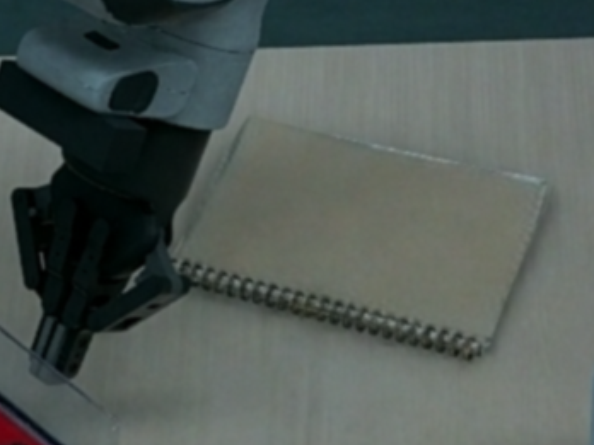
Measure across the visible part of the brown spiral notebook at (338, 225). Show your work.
True size ~ 20.8 cm
Edge pixels: (206, 190), (516, 273)
Size in pixels = sqrt((516 - 206)**2 + (273 - 190)**2) = 321 px
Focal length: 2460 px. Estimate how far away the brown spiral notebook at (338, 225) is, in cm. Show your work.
Distance = focal length * true size / size in pixels = 2460 * 20.8 / 321 = 159.4 cm
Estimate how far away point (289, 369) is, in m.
1.457
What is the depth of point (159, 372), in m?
1.465
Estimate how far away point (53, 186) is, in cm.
138.5
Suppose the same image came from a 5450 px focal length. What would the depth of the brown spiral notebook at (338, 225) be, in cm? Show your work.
Distance = focal length * true size / size in pixels = 5450 * 20.8 / 321 = 353.1 cm
